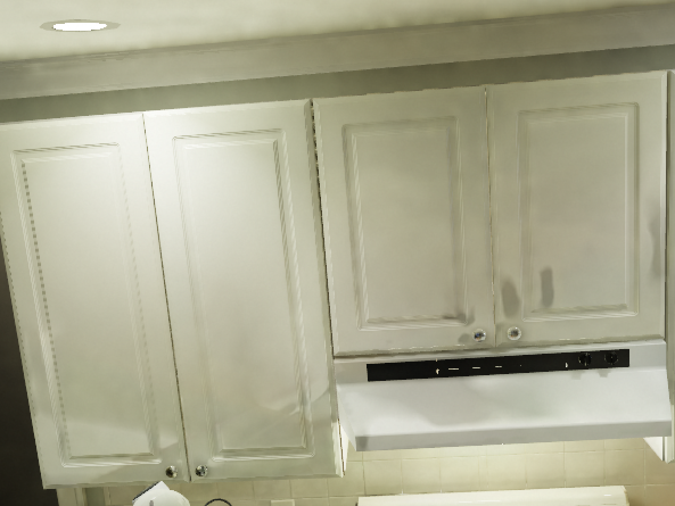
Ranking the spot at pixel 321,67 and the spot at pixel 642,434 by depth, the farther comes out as the spot at pixel 321,67.
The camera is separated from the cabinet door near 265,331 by 1.59 m.
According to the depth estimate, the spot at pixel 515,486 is 1.96 m from the camera.
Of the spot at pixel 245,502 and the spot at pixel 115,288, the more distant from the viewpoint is the spot at pixel 245,502.
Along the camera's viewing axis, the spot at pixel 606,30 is 1.68 m out.
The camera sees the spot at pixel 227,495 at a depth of 2.03 m.
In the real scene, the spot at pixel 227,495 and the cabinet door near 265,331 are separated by 0.71 m, point to point.
